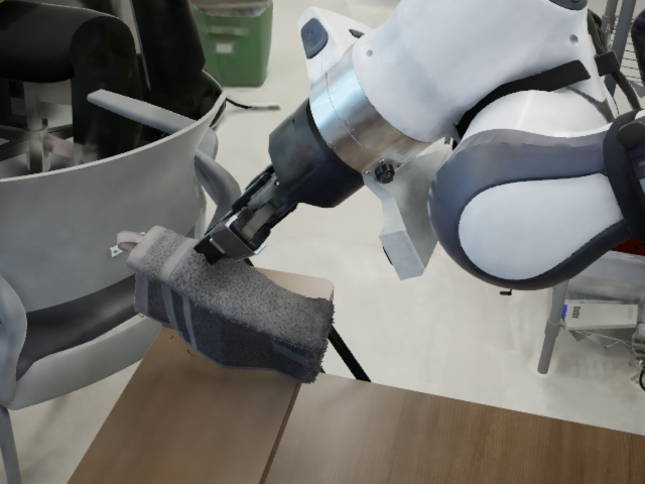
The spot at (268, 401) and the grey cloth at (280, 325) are 13cm apart.
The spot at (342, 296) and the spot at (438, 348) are 30cm apart.
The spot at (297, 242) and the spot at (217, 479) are 192cm apart.
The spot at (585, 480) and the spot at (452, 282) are 159cm apart.
